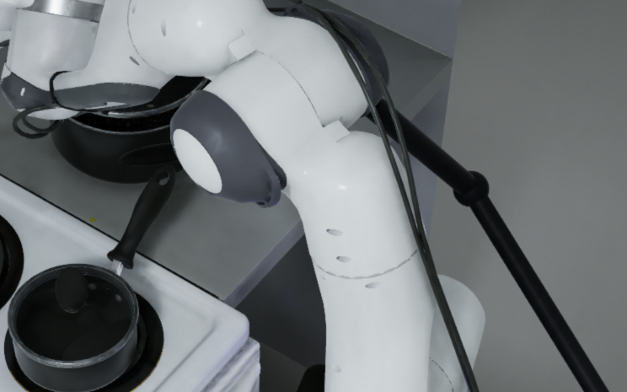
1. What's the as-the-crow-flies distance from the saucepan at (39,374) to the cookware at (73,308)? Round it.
Just about 0.1 m.
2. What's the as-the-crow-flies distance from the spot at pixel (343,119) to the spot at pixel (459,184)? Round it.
Just about 0.6 m.
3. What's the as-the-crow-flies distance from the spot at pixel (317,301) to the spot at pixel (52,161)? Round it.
Just about 0.9 m.
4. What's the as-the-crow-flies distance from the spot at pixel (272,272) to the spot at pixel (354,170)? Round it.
Just about 1.5 m.
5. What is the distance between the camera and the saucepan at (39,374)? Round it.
1.8 m from the camera.
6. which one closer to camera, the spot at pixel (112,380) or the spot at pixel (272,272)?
The nearer one is the spot at pixel (112,380).
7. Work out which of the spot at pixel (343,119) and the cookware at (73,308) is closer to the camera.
The nearer one is the spot at pixel (343,119).
